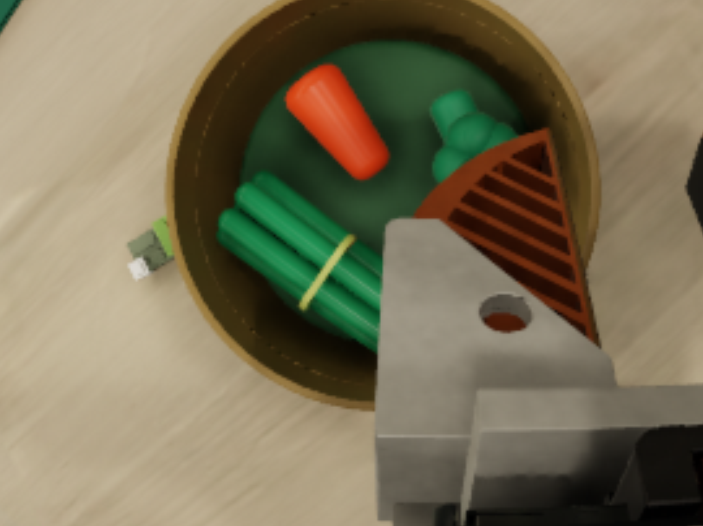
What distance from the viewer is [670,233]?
12.04 inches

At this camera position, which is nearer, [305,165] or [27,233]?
[305,165]

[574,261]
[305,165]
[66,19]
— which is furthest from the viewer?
[66,19]

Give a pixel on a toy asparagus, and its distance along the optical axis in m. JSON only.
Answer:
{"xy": [292, 264], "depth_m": 0.252}

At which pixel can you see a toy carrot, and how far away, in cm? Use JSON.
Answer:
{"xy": [329, 92], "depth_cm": 24.3}

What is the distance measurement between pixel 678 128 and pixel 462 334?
22.0 centimetres

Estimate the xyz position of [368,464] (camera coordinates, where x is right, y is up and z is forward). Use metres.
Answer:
(0.006, -0.089, 0.333)

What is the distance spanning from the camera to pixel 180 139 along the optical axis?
0.237 m

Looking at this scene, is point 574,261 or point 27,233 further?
point 27,233

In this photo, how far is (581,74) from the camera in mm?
306

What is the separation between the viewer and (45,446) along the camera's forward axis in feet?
1.175

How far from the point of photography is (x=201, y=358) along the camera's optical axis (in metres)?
0.341

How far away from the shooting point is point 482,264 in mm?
142

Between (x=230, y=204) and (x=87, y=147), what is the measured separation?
4.01 inches

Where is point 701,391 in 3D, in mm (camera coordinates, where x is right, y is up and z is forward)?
(49, -19, 101)

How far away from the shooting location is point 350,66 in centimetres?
26.1

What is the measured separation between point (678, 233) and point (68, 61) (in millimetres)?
288

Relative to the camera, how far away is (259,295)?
11.07 inches

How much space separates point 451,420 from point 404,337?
0.019 meters
